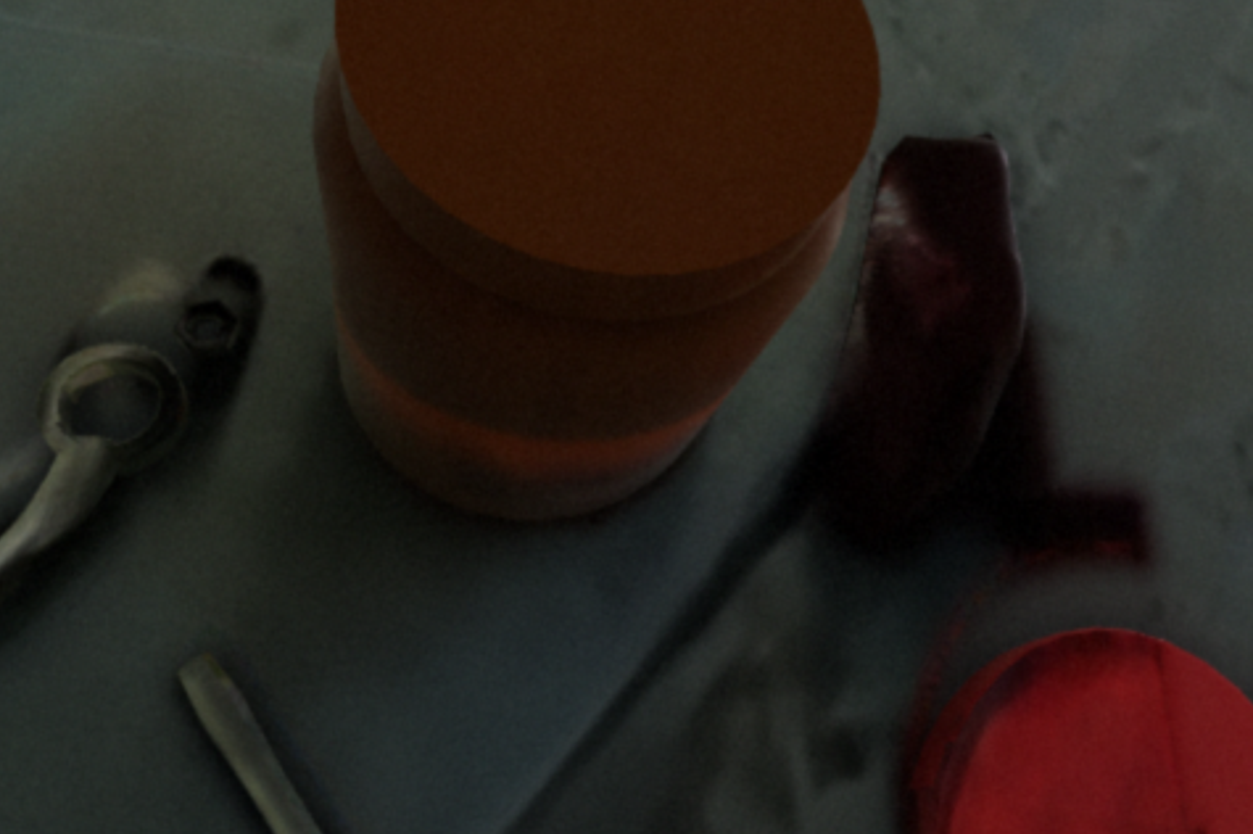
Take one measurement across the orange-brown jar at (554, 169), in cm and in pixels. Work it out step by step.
True span ≈ 8.8 cm
Opposite edges: (314, 122), (841, 227)
Span in the image = √((841 − 314)² + (227 − 122)²) = 537 px
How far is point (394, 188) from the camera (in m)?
0.16
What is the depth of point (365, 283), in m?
0.18
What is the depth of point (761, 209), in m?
0.17
